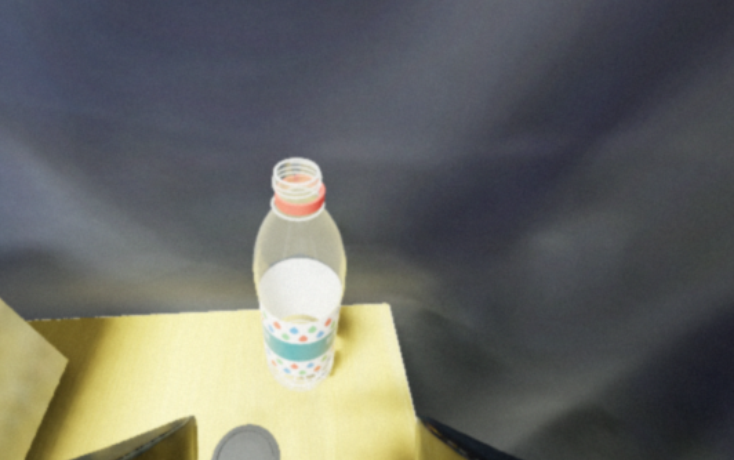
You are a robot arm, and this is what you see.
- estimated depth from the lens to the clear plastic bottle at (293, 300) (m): 0.225
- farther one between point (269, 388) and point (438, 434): point (269, 388)
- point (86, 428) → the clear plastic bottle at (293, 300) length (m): 0.240
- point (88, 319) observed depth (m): 0.343
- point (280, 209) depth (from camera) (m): 0.201
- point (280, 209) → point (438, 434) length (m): 0.151
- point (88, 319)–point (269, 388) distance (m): 0.216
